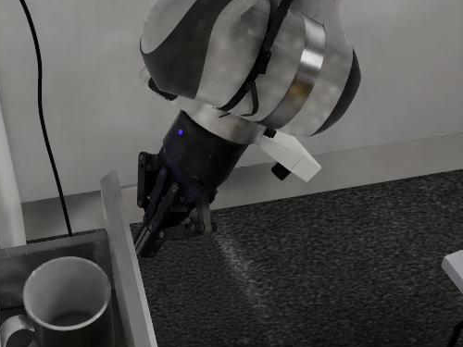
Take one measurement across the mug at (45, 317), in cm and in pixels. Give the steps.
Actual size ≈ 10.4 cm
Endpoints: (9, 317), (112, 317)
Apparent size = 112 - 9 = 103 px
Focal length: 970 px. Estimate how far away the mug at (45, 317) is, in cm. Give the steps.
Depth = focal length · actual size / apparent size = 970 · 10.4 / 103 = 97.9 cm
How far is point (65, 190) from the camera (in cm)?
194.6
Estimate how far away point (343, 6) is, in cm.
170.2
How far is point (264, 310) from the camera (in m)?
1.884
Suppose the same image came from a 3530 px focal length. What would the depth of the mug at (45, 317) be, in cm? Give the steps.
Depth = focal length · actual size / apparent size = 3530 · 10.4 / 103 = 356.4 cm
